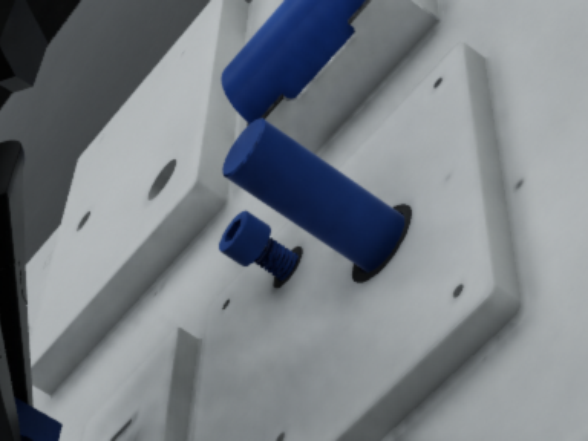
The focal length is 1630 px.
Please determine how far apart the blue bolt near (251,245) and the blue cylinder peg near (352,219) are.
(A) 12.2 centimeters
(B) 7.9 centimeters
(C) 3.3 centimeters
(D) 5.1 centimeters
D

the depth at the blue cylinder peg near (352,219)?
(A) 37.6 centimeters
(B) 18.4 centimeters
A

the large blue cylinder near (305,25) or the spot at (412,190) nearer to camera
(A) the spot at (412,190)
(B) the large blue cylinder near (305,25)
A

How far does the blue bolt near (251,245) lie from the point of view of this shot?
(A) 7.5 centimeters
(B) 23.6 centimeters
(C) 42.1 centimeters
(D) 13.3 centimeters
C

how far away is the spot at (241,368) from the camera in this shot
(A) 66.0 centimeters
(B) 41.8 centimeters
(C) 26.5 centimeters
B

What's the straight distance from the large blue cylinder near (305,25) over to the spot at (95,8)?
(A) 28.7 centimeters
(B) 55.4 centimeters
B

What is the depth value of the spot at (268,285)?
(A) 13.3 centimeters
(B) 43.5 centimeters
(C) 24.1 centimeters
B

